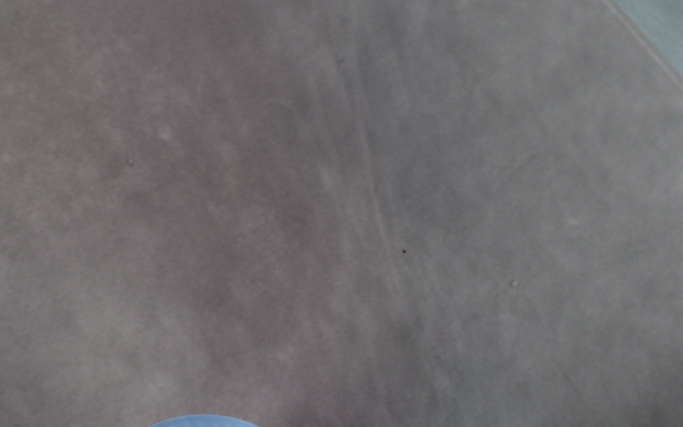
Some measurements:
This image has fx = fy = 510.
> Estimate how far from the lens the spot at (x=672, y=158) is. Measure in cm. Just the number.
65.2
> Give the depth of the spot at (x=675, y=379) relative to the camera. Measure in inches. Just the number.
20.2
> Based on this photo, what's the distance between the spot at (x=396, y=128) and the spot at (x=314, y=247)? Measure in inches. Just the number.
5.9
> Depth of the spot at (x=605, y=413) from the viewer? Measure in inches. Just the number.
18.1
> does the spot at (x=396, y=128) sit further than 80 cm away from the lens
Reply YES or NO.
NO
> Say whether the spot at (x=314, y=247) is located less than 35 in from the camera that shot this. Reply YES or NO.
YES
